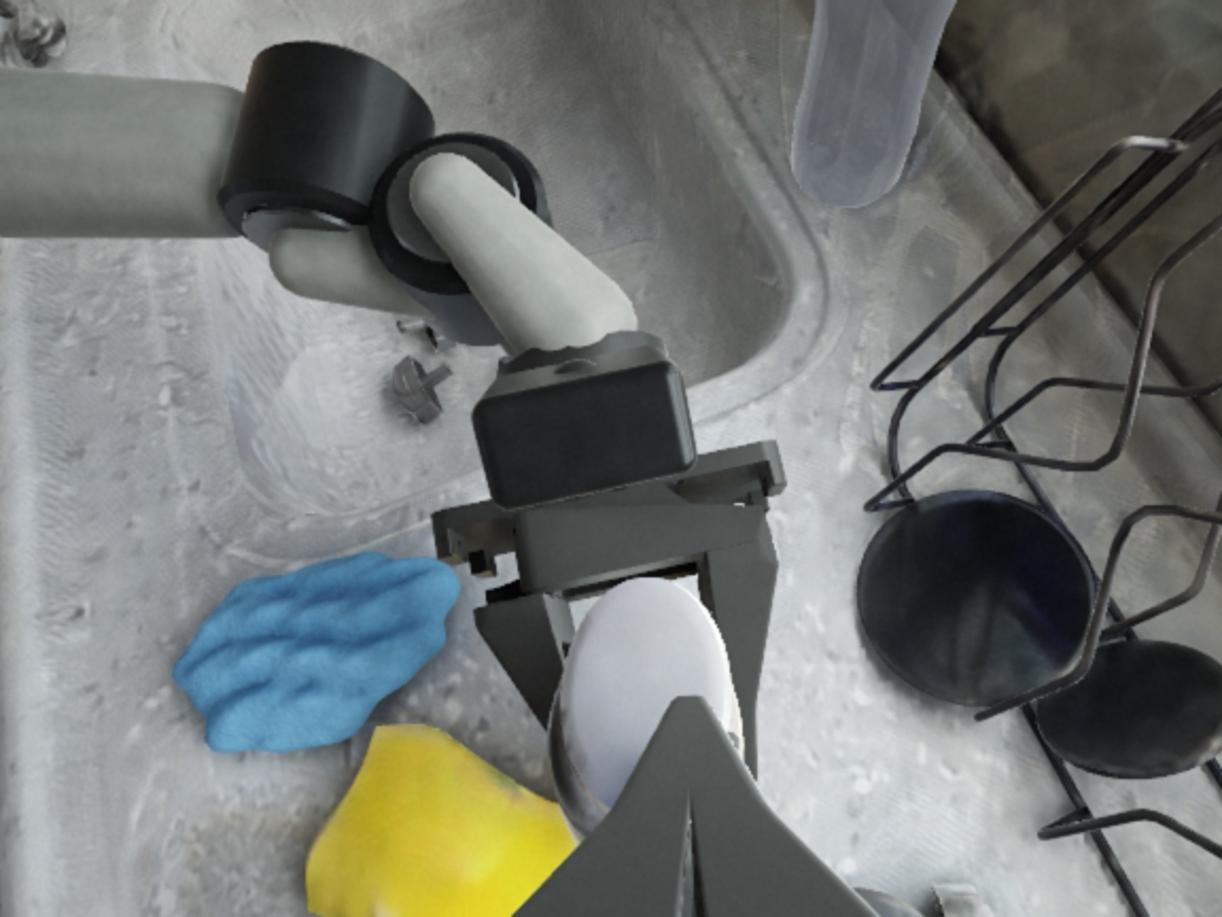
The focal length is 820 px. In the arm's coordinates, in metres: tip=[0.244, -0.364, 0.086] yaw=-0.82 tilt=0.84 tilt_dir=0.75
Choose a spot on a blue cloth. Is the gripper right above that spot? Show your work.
Blue cloth: pixel (312, 629)
Where the gripper would land: (692, 741)
Gap right in the picture ≈ -0.160 m
Gap up in the picture ≈ 0.069 m
Picture right, in the arm's axes = (cos(yaw), sin(yaw)) = (cos(-0.82), sin(-0.82)) = (0.682, -0.731)
Picture up, in the arm's axes = (-sin(yaw), cos(yaw)) = (0.731, 0.682)
Move = gap right × picture right + gap up × picture up = -0.160 × (0.682, -0.731) + 0.069 × (0.731, 0.682) = (-0.059, 0.164) m
Target = tip + move = (0.244, -0.364) + (-0.059, 0.164) = (0.185, -0.200) m
Distance to move = √((-0.059)² + 0.164²) = 0.174 m
Lined up (within 0.02 m)? 0.174 ≥ 0.02, so no
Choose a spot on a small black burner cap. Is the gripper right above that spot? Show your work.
Small black burner cap: pixel (1155, 697)
Where the gripper would land: (692, 741)
Gap right in the picture ≈ 0.173 m
Gap up in the picture ≈ 0.031 m
Picture right, in the arm's axes = (cos(yaw), sin(yaw)) = (cos(-0.82), sin(-0.82)) = (0.682, -0.731)
Picture up, in the arm's axes = (-sin(yaw), cos(yaw)) = (0.731, 0.682)
Move = gap right × picture right + gap up × picture up = 0.173 × (0.682, -0.731) + 0.031 × (0.731, 0.682) = (0.141, -0.105) m
Target = tip + move = (0.244, -0.364) + (0.141, -0.105) = (0.385, -0.469) m
Distance to move = √(0.141² + (-0.105)²) = 0.176 m
Lined up (within 0.02 m)? 0.176 ≥ 0.02, so no
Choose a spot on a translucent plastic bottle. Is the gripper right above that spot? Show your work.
Translucent plastic bottle: pixel (894, 45)
Where the gripper would land: (692, 741)
Gap right in the picture ≈ 0.099 m
Gap up in the picture ≈ 0.300 m
Picture right, in the arm's axes = (cos(yaw), sin(yaw)) = (cos(-0.82), sin(-0.82)) = (0.682, -0.731)
Picture up, in the arm's axes = (-sin(yaw), cos(yaw)) = (0.731, 0.682)
Move = gap right × picture right + gap up × picture up = 0.099 × (0.682, -0.731) + 0.300 × (0.731, 0.682) = (0.287, 0.132) m
Target = tip + move = (0.244, -0.364) + (0.287, 0.132) = (0.531, -0.232) m
Distance to move = √(0.287² + 0.132²) = 0.316 m
Lined up (within 0.02 m)? 0.316 ≥ 0.02, so no
